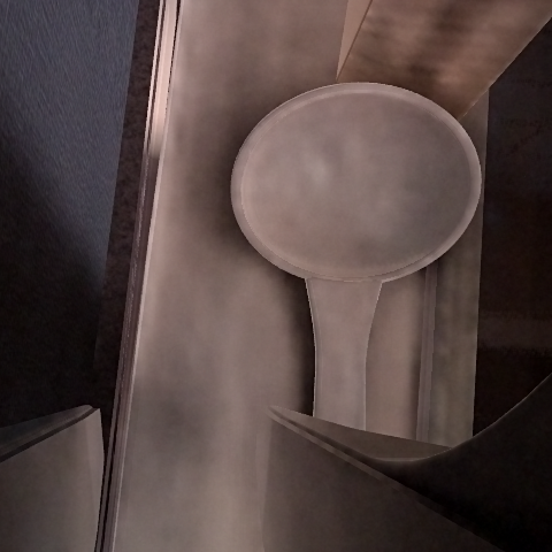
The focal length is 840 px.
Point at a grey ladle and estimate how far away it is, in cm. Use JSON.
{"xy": [368, 185], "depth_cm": 14.4}
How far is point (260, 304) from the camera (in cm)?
14.4
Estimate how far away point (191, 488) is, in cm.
13.9
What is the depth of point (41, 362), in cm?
50.5
